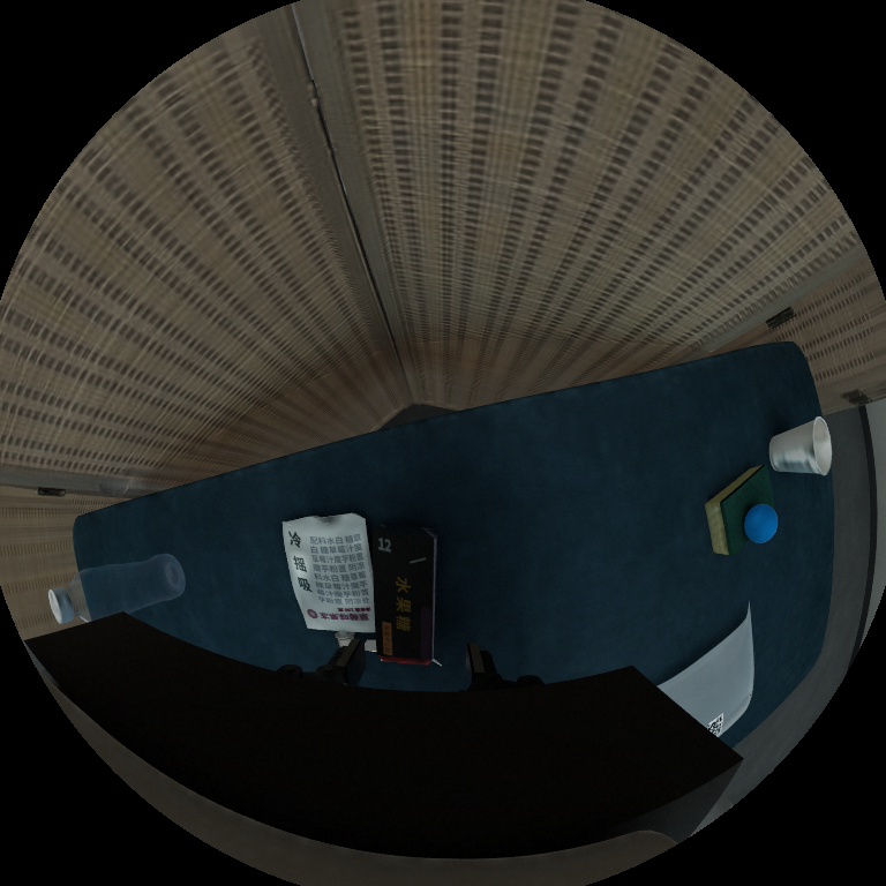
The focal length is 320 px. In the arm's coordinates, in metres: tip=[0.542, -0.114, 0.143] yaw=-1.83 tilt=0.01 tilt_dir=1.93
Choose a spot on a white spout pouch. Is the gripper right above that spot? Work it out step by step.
White spout pouch: pixel (321, 556)
Where the gripper would land: (422, 615)
Gap right in the picture ~ -0.091 m
Gap up in the picture ~ 0.042 m
Picture right, in the arm's axes = (cos(yaw), sin(yaw)) = (cos(-1.83), sin(-1.83)) = (-0.256, -0.967)
Picture up, in the arm's axes = (-sin(yaw), cos(yaw)) = (0.967, -0.256)
Move = gap right * picture right + gap up * picture up = -0.091 * (-0.256, -0.967) + 0.042 * (0.967, -0.256) = (0.064, 0.077) m
New position = tip + move = (0.542, -0.114) + (0.064, 0.077) = (0.606, -0.037) m
Distance to move = sqrt(0.064**2 + 0.077**2) = 0.100 m
Lined up (within 0.02 m)? 0.100 >= 0.02, so no
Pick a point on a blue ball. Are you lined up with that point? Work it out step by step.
Blue ball: pixel (760, 531)
Where the gripper would land: (422, 615)
Gap right in the picture ~ 0.359 m
Gap up in the picture ~ 0.040 m
Picture right, in the arm's axes = (cos(yaw), sin(yaw)) = (cos(-1.83), sin(-1.83)) = (-0.256, -0.967)
Picture up, in the arm's axes = (-sin(yaw), cos(yaw)) = (0.967, -0.256)
Move = gap right * picture right + gap up * picture up = 0.359 * (-0.256, -0.967) + 0.040 * (0.967, -0.256) = (-0.053, -0.357) m
New position = tip + move = (0.542, -0.114) + (-0.053, -0.357) = (0.489, -0.471) m
Distance to move = sqrt((-0.053)**2 + (-0.357)**2) = 0.361 m
Lined up (within 0.02 m)? 0.361 >= 0.02, so no
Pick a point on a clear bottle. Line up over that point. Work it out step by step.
Clear bottle: pixel (158, 580)
Where the gripper would land: (422, 615)
Gap right in the picture ~ -0.290 m
Gap up in the picture ~ -0.011 m (measured in the arm's xy plane; from this camera angle, the point appears above the landing spot)
Picture right, in the arm's axes = (cos(yaw), sin(yaw)) = (cos(-1.83), sin(-1.83)) = (-0.256, -0.967)
Picture up, in the arm's axes = (-sin(yaw), cos(yaw)) = (0.967, -0.256)
Move = gap right * picture right + gap up * picture up = -0.290 * (-0.256, -0.967) + (-0.011) * (0.967, -0.256) = (0.064, 0.283) m
New position = tip + move = (0.542, -0.114) + (0.064, 0.283) = (0.606, 0.169) m
Distance to move = sqrt(0.064**2 + 0.283**2) = 0.290 m
Already lined up (within 0.02 m)? 0.290 >= 0.02, so no
